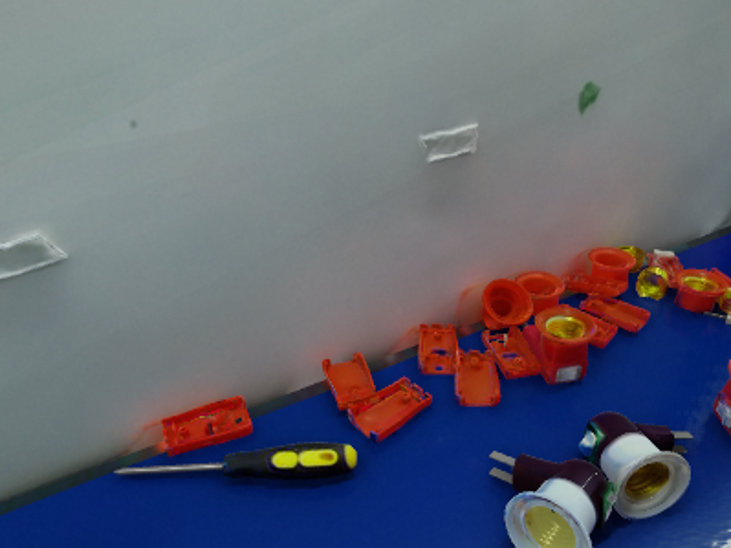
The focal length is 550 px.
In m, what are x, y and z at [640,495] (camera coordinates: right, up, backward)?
(0.158, -0.127, -0.295)

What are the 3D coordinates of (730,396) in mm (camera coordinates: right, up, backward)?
(243, -82, -338)

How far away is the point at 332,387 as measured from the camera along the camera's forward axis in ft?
1.26

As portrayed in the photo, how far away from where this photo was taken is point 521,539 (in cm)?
28.1

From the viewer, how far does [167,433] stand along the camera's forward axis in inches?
14.33

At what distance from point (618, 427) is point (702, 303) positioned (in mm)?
215

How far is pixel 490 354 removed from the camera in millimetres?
412

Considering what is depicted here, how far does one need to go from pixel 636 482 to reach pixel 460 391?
122 millimetres

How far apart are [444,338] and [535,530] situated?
0.18m

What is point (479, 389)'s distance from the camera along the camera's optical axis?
1.269 ft

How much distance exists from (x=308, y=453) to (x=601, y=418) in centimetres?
17.8

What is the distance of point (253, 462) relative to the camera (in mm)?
325

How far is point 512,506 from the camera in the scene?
0.28 m

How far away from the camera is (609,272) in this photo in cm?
49.0

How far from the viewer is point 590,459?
1.030 ft

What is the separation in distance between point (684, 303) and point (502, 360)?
19.0 cm

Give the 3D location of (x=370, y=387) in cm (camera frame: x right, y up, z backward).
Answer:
(0.6, -8.2, -39.0)
